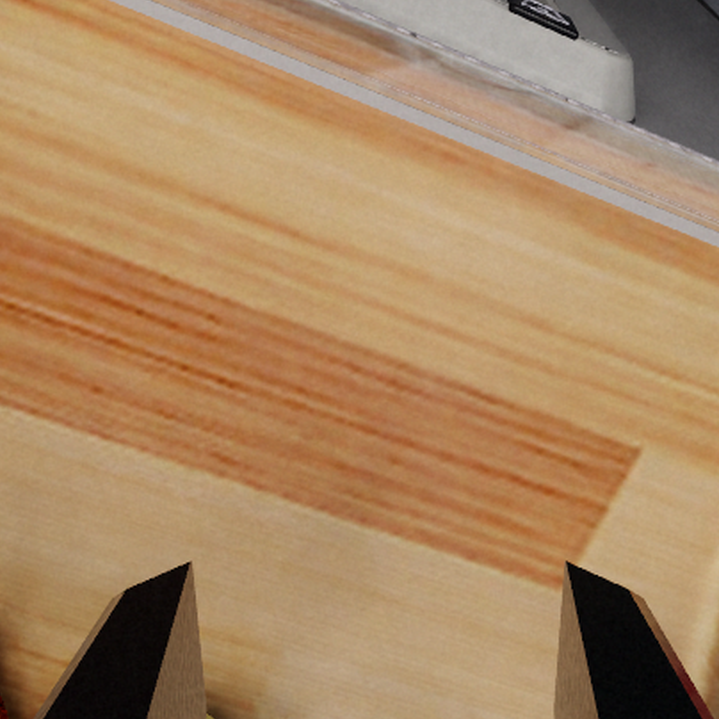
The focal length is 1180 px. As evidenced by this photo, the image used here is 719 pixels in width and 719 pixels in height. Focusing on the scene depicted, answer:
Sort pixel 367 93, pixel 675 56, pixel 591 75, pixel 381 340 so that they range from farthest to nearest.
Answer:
1. pixel 675 56
2. pixel 591 75
3. pixel 381 340
4. pixel 367 93

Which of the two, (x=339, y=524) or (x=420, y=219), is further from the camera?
(x=339, y=524)

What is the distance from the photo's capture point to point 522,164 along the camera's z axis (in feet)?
0.554

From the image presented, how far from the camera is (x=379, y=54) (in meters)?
0.176

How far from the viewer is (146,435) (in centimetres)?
19.5

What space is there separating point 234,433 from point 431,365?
0.034m

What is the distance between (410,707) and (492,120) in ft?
0.373

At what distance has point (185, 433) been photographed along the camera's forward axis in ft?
0.638

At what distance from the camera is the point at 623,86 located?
0.292 m

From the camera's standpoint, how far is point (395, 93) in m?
0.165

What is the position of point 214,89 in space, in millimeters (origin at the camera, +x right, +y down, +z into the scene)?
(-20, -38, 165)

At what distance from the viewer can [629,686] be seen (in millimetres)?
124

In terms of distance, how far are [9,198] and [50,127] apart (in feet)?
0.043

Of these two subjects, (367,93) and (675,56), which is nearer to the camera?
(367,93)

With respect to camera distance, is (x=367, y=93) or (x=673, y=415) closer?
(x=367, y=93)

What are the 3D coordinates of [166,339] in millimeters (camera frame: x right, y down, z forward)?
(-30, -3, 186)

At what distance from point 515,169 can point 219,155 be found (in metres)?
0.043

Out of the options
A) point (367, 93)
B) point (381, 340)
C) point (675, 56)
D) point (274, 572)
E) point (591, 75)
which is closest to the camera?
point (367, 93)

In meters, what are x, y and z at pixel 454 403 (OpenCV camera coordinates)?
(0.015, 0.007, 0.190)

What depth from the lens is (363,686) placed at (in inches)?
8.73

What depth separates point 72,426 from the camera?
0.637 ft

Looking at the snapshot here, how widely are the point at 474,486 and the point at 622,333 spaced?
3.7 centimetres
